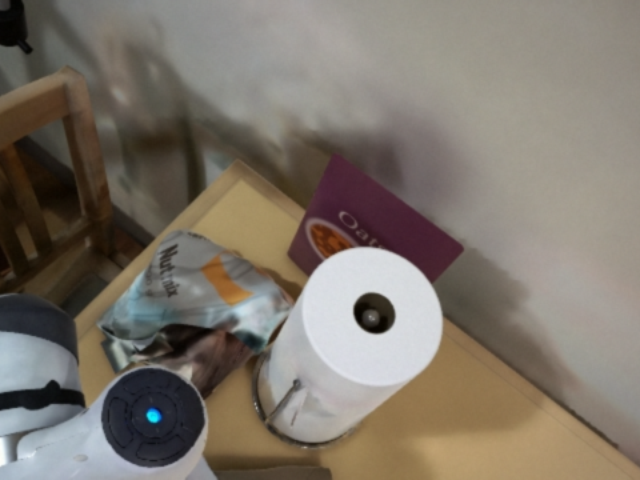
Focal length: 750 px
Question: Quick one: the snack bag at (200, 290) or the white paper towel roll at (352, 364), which is farther out from the camera?
Answer: snack bag

Question: How far is the spot at pixel (208, 102) from the white paper towel roll at (352, 364), in inches? Digits only.
Answer: 24.8

Question: Looking at this photo, is the spot at pixel (208, 102) farther from the camera than the wooden chair at (0, 126)?
Answer: yep

Question: Tell me the distance between the wooden chair at (0, 126) and the snack bag at (200, 290). [inches] Digits only.
Answer: 12.8

